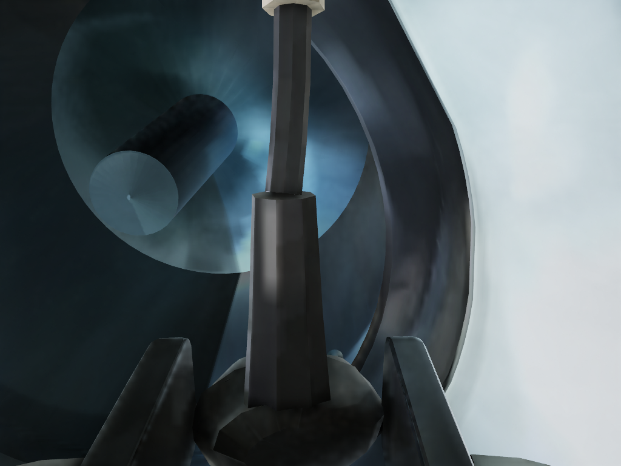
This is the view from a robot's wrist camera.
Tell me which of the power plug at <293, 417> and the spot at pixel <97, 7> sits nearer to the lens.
The power plug at <293, 417>
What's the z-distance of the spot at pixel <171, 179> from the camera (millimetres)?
Approximately 430 mm
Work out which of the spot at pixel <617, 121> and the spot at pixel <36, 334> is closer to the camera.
The spot at pixel <617, 121>
